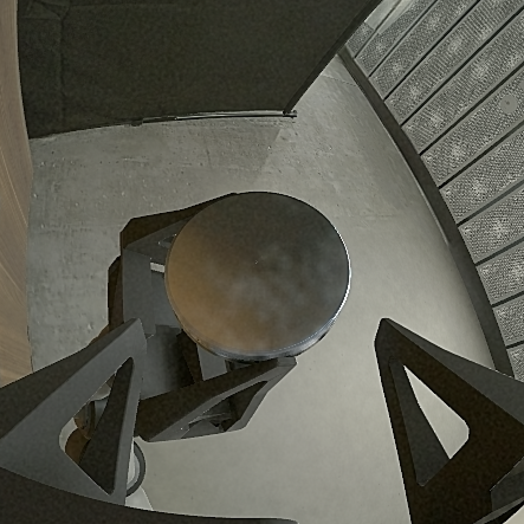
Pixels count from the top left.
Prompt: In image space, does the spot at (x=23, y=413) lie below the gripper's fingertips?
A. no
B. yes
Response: B. yes

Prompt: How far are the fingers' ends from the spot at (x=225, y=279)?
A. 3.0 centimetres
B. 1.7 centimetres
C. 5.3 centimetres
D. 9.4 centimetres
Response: A. 3.0 centimetres

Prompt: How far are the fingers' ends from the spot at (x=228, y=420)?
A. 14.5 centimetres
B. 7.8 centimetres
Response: B. 7.8 centimetres

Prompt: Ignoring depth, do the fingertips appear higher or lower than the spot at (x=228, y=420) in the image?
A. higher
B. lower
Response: A. higher

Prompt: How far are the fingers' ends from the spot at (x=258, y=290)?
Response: 2.2 centimetres

